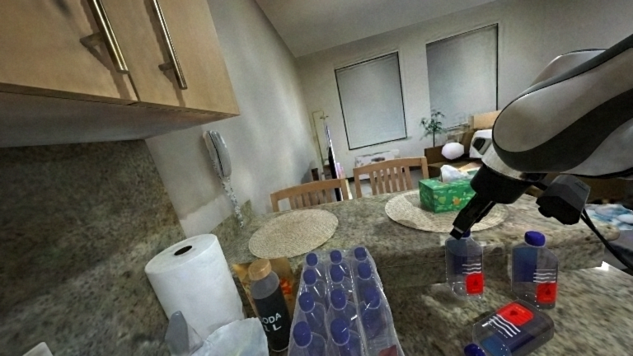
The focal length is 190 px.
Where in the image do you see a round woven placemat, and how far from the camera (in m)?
(398, 207), 0.813 m

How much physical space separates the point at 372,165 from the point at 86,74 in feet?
4.109

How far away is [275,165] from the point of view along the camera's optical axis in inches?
64.98

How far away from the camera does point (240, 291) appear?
2.097ft

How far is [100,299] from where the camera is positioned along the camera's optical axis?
399 mm

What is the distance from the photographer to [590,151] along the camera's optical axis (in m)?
0.179

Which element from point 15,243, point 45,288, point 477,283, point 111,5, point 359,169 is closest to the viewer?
point 111,5

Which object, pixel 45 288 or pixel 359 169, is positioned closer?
pixel 45 288

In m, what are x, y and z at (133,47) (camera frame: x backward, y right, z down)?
(-0.255, -0.242, -0.173)

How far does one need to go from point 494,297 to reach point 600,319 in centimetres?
16.6

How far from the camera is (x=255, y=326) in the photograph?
41.1cm

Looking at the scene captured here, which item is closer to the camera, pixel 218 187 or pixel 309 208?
pixel 218 187

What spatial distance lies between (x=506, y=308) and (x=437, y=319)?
0.467 feet

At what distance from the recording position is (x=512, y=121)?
21.8cm

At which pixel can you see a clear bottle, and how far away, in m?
(542, 268), 0.414 m

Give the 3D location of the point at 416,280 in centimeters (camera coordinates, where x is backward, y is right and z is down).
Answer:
(-56.7, 29.5, 30.2)

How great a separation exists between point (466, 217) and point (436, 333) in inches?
11.56

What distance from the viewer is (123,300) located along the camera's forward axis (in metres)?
0.436

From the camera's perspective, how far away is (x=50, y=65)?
0.573 feet
